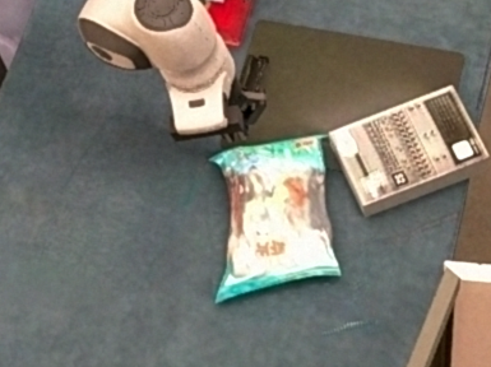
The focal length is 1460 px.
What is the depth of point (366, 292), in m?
1.975
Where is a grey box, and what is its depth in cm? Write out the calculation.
Position in the image: (374, 167)
Endpoints: (345, 175), (474, 126)
Apparent size = √((474 − 345)² + (175 − 126)²) = 138 px
True size ≈ 19.1 cm
Distance = focal length × true size / apparent size = 1460 × 19.1 / 138 = 202.1 cm
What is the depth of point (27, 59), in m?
2.231
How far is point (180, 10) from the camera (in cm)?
173.7
